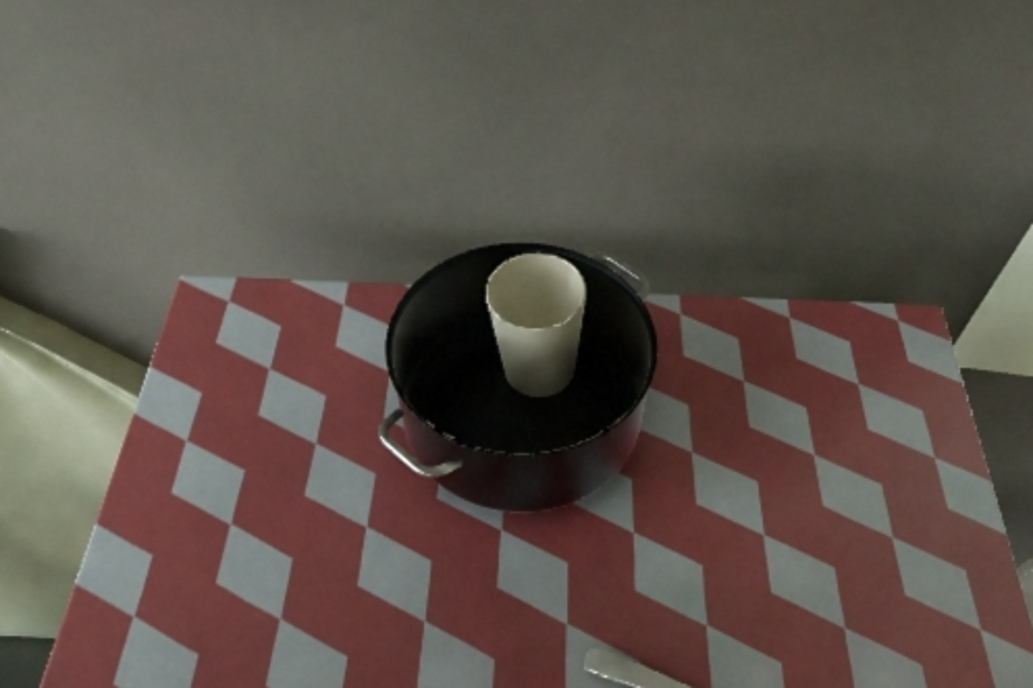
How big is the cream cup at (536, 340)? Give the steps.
Physical size ≈ 10.4 cm
Edges: (536, 253), (536, 397)
Apparent size = 397 − 253 = 144 px
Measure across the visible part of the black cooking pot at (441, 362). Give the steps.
Physical size ≈ 19.0 cm
Edges: (499, 511), (535, 243)
Apparent size = √((535 − 499)² + (511 − 243)²) = 270 px
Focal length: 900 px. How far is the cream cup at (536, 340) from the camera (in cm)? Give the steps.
Distance from the camera = focal length × physical size / apparent size = 900 × 10.4 / 144 = 65.0 cm
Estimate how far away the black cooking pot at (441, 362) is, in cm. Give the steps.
Distance from the camera = focal length × physical size / apparent size = 900 × 19.0 / 270 = 63.3 cm
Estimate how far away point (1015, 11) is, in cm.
61.2
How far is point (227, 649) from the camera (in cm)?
54.4
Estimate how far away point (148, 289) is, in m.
0.851
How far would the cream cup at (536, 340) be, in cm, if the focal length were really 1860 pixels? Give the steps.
Distance from the camera = focal length × physical size / apparent size = 1860 × 10.4 / 144 = 134.3 cm
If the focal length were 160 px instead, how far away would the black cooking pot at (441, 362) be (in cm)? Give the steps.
Distance from the camera = focal length × physical size / apparent size = 160 × 19.0 / 270 = 11.3 cm
